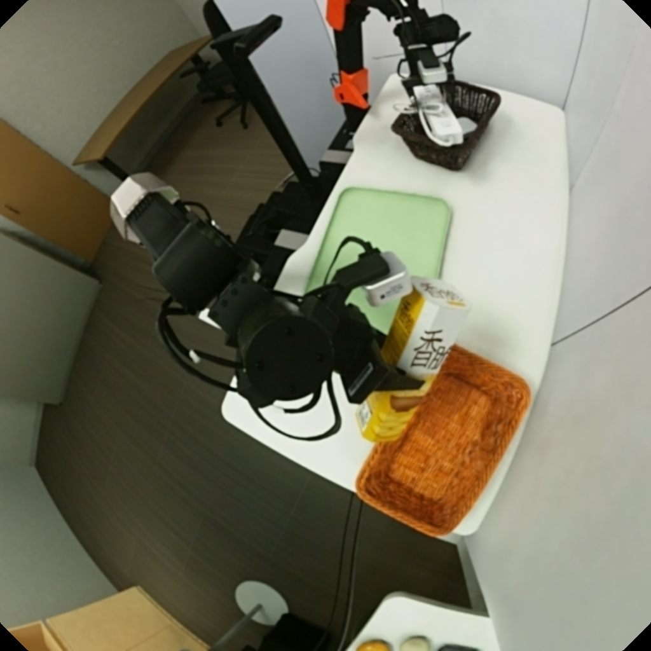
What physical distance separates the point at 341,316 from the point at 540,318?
1.546 ft

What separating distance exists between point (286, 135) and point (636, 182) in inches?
27.17

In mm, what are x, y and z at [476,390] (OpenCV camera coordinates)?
(271, 117, 492)

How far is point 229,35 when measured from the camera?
1.116 ft

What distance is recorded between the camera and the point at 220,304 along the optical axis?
21.2cm

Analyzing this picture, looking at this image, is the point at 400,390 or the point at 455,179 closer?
the point at 400,390

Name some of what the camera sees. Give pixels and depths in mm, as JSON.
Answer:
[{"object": "white power strip", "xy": [442, 129], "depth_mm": 458}]

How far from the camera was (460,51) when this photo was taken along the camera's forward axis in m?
0.596

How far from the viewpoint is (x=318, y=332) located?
18.4 centimetres

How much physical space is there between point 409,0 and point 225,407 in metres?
0.916

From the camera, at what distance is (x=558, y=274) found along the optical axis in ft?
1.645

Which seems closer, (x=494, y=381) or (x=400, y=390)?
(x=400, y=390)

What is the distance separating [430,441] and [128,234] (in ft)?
1.805

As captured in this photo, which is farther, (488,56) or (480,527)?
(488,56)

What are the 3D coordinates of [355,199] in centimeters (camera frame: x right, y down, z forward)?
(7.0, -30.0, 67.7)

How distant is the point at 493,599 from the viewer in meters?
0.246

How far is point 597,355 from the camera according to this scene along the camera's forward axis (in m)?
0.285

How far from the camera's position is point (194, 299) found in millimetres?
220
